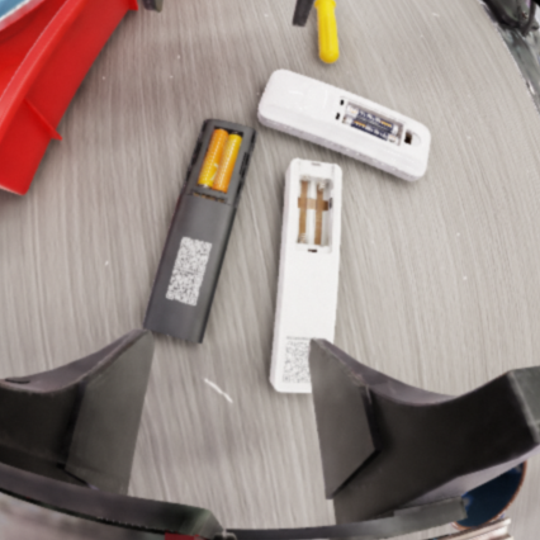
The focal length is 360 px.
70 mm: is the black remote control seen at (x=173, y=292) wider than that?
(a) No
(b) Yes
a

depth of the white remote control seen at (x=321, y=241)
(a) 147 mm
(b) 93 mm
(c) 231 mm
c

